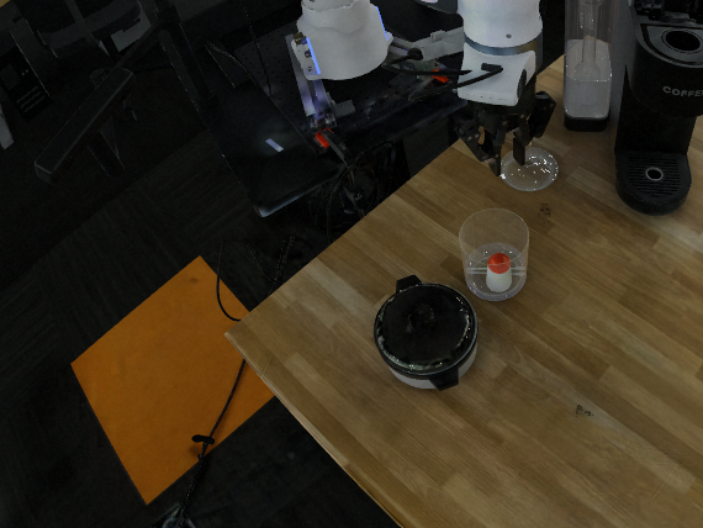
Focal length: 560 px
The true width of the black pot lid at (407, 321) is 12.1 cm.
Seen from the camera, the black pot lid at (407, 321) lies at a depth of 66.4 cm.
